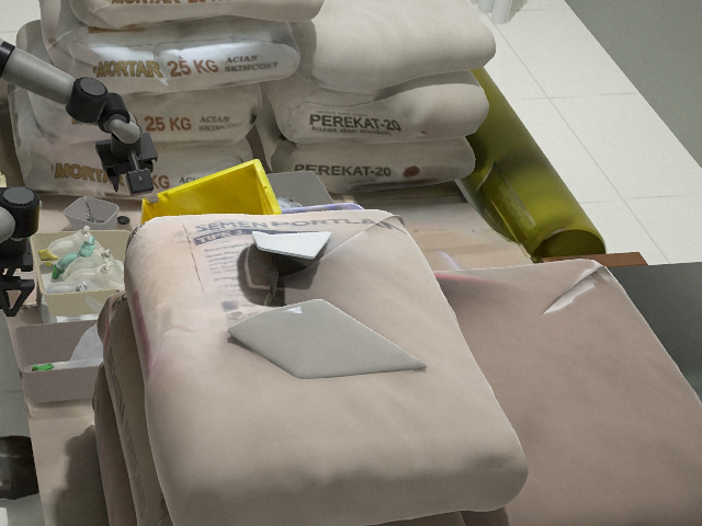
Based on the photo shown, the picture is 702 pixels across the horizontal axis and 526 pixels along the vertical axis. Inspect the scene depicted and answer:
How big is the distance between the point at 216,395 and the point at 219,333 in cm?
15.5

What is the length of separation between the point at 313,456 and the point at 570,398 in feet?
1.716

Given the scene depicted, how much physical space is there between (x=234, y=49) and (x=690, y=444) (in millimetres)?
1235

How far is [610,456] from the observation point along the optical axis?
2.573 meters

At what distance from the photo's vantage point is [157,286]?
2589 millimetres

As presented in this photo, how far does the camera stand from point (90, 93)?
10.613ft

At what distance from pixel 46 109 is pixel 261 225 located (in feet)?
3.019

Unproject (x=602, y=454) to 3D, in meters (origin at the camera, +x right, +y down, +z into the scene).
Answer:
(0.346, 0.263, 2.575)

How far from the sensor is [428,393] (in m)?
2.406

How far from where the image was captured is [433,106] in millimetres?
3606

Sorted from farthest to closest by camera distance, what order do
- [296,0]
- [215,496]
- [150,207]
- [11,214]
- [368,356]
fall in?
[296,0] → [150,207] → [11,214] → [368,356] → [215,496]

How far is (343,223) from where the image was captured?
273.2 cm

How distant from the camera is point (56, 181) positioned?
3.517m

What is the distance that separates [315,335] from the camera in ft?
8.055

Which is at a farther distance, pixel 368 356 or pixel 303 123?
pixel 303 123

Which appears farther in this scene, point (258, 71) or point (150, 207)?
point (258, 71)

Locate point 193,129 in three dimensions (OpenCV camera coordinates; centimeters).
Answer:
(-29.5, -24.9, 350.1)

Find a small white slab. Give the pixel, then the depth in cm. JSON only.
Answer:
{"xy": [299, 249], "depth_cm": 257.9}
